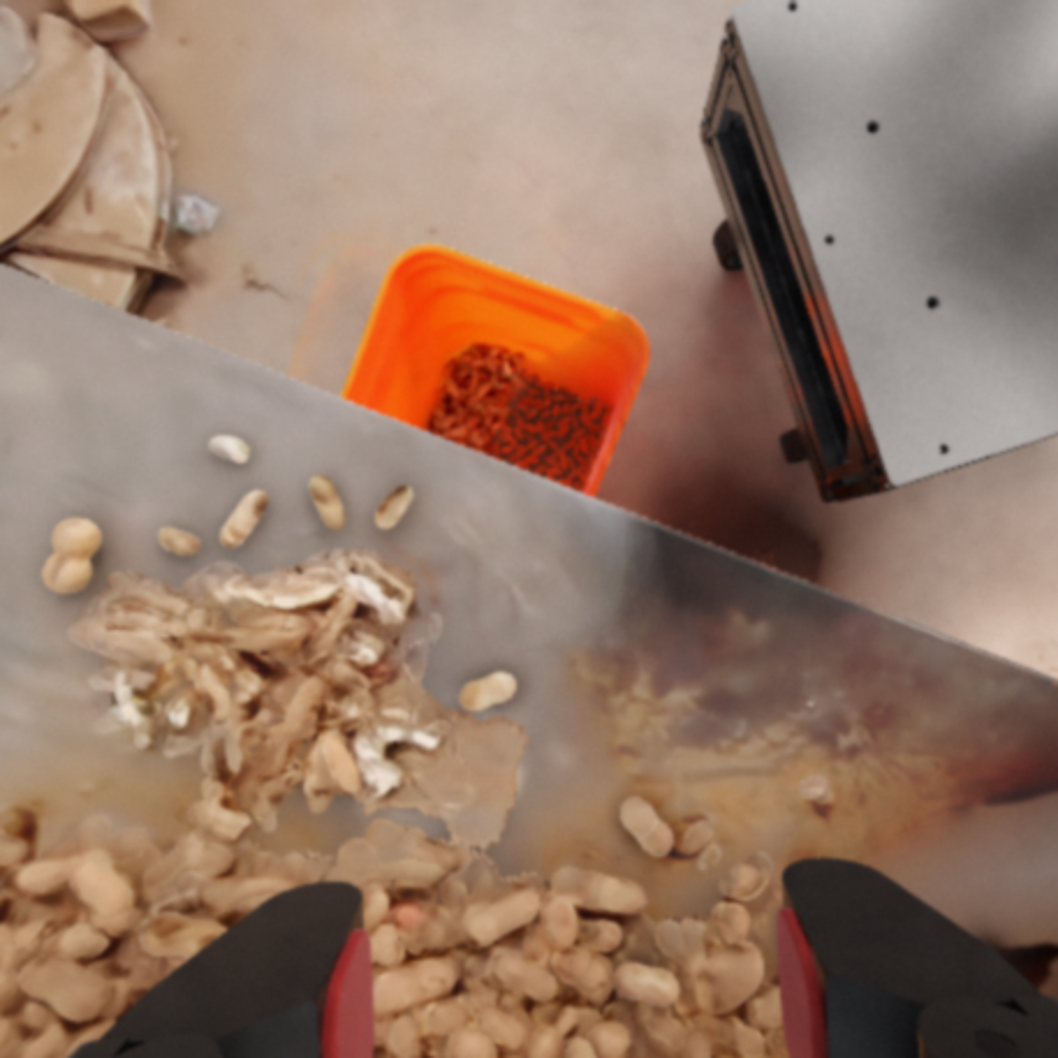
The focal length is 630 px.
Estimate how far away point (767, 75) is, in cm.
63.5
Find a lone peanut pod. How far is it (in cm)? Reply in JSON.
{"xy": [77, 575], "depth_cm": 28.1}
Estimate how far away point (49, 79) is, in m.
1.06
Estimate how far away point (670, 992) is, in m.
0.26
